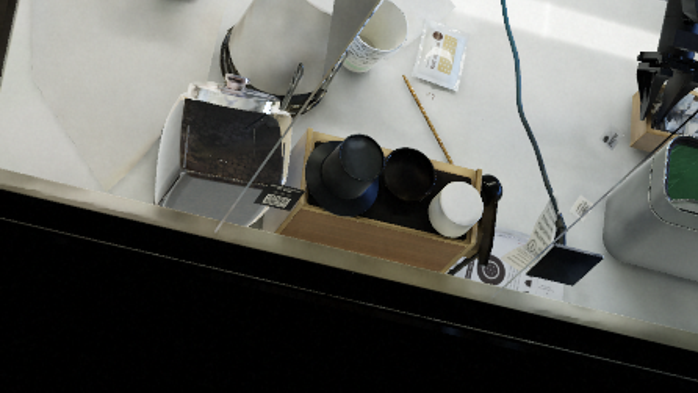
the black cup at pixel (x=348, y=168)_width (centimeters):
10
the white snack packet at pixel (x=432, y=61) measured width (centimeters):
7
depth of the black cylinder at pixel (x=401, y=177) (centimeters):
305
